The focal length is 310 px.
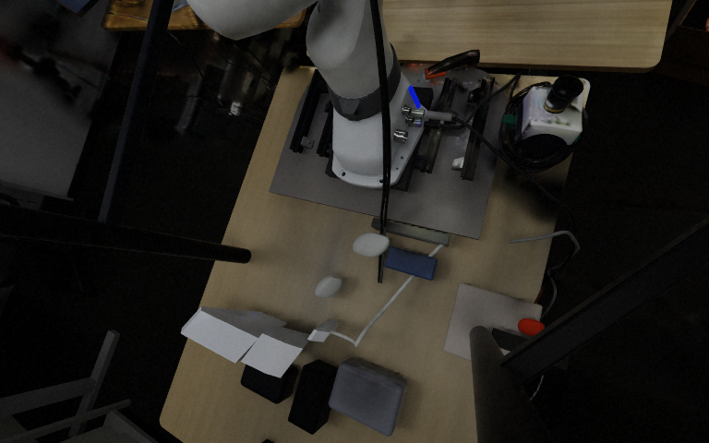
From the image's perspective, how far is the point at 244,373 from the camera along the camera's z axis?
0.60 m

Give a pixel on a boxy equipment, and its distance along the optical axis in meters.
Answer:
(541,116), 0.465 meters

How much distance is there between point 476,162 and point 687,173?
1171mm

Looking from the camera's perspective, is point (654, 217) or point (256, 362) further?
point (654, 217)

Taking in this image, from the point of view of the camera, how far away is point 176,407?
70.3 cm

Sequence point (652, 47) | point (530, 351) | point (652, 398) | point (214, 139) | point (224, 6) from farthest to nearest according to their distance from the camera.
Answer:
1. point (214, 139)
2. point (652, 398)
3. point (652, 47)
4. point (224, 6)
5. point (530, 351)

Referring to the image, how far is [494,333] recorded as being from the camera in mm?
469

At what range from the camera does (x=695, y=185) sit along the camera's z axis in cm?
113.3

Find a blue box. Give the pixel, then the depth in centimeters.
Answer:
[419,262], 54.0 centimeters

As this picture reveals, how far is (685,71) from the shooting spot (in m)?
1.18

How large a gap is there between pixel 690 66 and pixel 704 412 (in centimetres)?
121.1

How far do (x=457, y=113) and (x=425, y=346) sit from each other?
1.439 feet

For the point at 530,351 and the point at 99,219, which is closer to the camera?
the point at 530,351

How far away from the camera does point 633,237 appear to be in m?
1.16

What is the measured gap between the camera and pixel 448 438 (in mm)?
510

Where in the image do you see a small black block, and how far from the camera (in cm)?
[316,413], 53.0 cm

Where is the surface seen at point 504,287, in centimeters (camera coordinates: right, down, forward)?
(25.6, 11.3, 52.7)

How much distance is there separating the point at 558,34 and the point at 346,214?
68.6 cm

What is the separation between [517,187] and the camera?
552 millimetres

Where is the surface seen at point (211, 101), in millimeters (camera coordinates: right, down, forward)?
(-956, -808, 2070)
